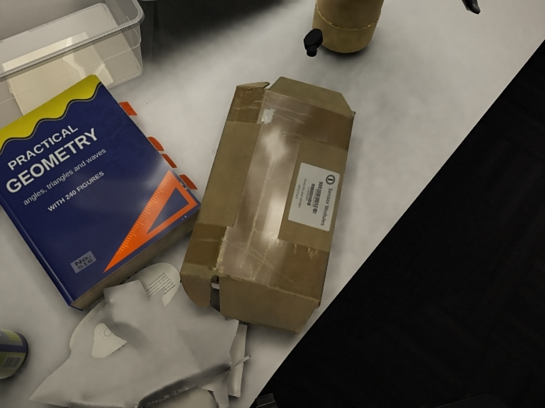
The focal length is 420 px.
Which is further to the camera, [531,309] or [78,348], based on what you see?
[531,309]

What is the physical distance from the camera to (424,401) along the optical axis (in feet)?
3.728

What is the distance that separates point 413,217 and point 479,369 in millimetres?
463

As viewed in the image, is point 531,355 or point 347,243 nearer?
point 347,243

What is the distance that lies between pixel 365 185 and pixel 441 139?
134 millimetres

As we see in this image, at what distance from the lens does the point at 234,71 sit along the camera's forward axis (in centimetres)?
61.9

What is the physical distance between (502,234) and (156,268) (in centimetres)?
117.3

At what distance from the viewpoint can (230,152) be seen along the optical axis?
50.7 cm

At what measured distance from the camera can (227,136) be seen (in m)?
0.518

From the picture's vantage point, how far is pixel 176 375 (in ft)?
1.476

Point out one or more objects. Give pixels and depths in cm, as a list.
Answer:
- brown cardboard box (289, 188): 49.5 cm
- blue book (96, 214): 48.9 cm
- crumpled plastic bag (187, 352): 46.7 cm
- off-white paper (166, 271): 51.2 cm

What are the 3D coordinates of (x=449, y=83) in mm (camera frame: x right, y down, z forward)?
(264, -179, 626)

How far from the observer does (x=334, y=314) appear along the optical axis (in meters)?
1.207

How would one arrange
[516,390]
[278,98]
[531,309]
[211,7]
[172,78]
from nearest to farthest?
[278,98]
[172,78]
[211,7]
[516,390]
[531,309]

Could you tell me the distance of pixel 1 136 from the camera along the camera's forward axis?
518 mm

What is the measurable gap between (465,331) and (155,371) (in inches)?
40.34

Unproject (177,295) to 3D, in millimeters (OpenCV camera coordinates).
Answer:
(-113, 109, 499)

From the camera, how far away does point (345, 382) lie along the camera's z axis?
3.760ft
